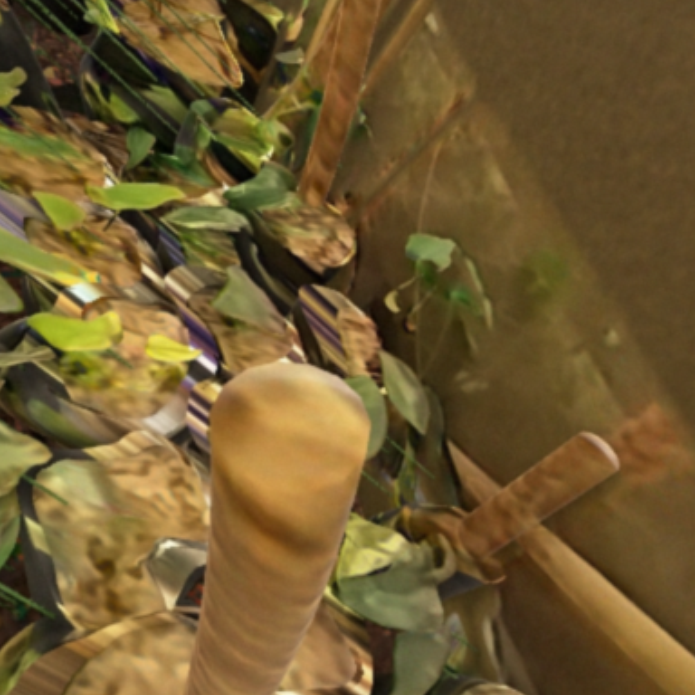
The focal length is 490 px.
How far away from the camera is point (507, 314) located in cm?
42.2

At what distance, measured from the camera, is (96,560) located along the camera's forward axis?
0.332 metres

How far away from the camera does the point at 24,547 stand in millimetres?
330

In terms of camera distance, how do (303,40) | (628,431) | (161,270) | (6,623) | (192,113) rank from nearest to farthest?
(628,431) < (6,623) < (161,270) < (192,113) < (303,40)

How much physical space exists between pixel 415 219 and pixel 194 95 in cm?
31.2

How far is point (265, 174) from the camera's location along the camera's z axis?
526 mm

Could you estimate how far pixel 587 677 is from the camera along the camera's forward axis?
14.65 inches

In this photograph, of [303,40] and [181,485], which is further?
[303,40]

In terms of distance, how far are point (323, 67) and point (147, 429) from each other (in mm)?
436

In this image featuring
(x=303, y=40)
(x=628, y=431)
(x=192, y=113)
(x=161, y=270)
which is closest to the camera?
(x=628, y=431)

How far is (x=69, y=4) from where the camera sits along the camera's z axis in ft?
2.244

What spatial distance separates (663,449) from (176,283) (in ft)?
1.296

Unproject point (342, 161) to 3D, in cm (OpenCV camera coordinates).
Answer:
(-0.6, -23.1, 60.6)

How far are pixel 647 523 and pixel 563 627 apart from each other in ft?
0.365

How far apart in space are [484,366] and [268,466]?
0.383 m

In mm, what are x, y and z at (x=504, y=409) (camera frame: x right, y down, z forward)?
(131, 52, 425)

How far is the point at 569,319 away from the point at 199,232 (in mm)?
368

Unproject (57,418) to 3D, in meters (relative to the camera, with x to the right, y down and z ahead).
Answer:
(-0.220, 0.054, 0.361)

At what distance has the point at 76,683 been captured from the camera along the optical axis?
294 millimetres

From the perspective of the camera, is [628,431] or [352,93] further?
[352,93]

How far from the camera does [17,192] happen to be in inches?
17.29

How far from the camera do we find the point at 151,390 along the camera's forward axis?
1.329ft

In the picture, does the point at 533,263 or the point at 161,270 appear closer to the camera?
the point at 533,263
